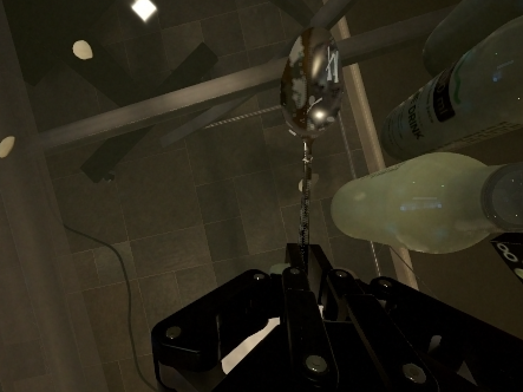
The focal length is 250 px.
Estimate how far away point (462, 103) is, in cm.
12.8
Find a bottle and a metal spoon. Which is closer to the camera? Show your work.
Bottle: pixel (411, 206), depth ≈ 10.8 cm
Metal spoon: pixel (309, 87), depth ≈ 17.9 cm
Depths: 10.8 < 17.9
Closer: bottle
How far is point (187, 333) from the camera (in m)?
0.082
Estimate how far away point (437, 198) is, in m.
0.100
